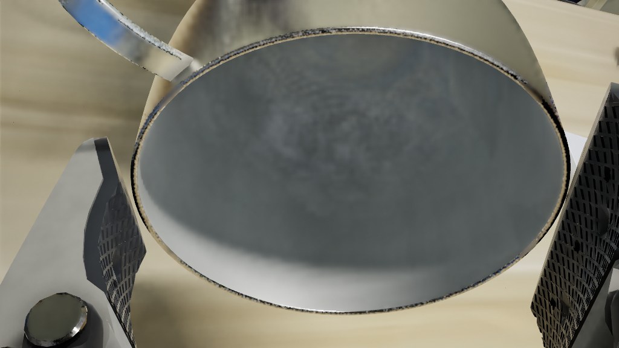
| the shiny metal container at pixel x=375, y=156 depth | 17.3 cm |
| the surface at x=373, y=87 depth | 17.0 cm |
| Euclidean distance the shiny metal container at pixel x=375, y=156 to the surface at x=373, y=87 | 1.8 cm |
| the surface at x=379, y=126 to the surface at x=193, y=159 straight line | 5.2 cm |
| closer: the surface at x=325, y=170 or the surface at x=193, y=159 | the surface at x=193, y=159 |
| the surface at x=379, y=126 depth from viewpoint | 17.3 cm |
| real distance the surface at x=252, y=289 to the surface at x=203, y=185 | 2.7 cm |
